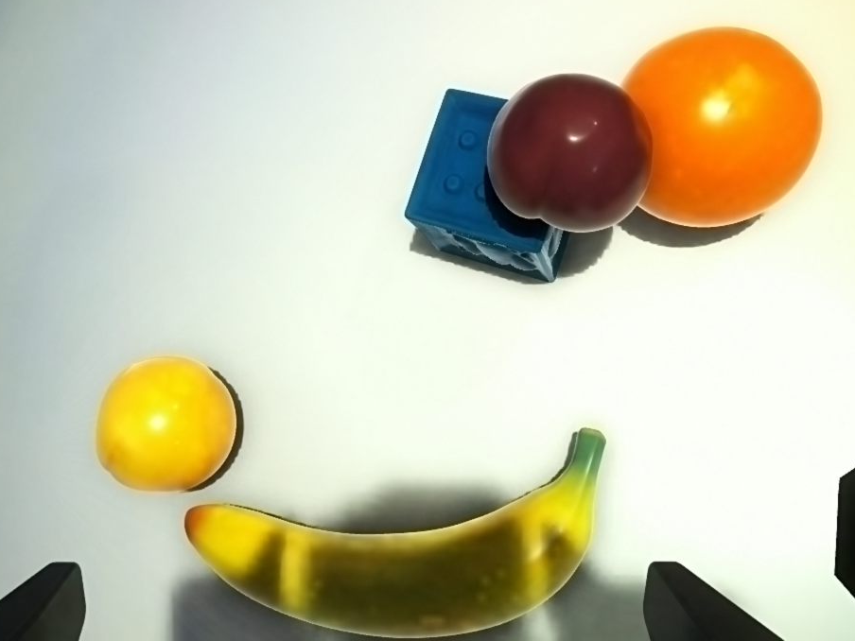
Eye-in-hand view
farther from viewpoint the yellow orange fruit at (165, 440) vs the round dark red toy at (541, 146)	the yellow orange fruit
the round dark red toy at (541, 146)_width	5 cm
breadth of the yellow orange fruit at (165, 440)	6 cm
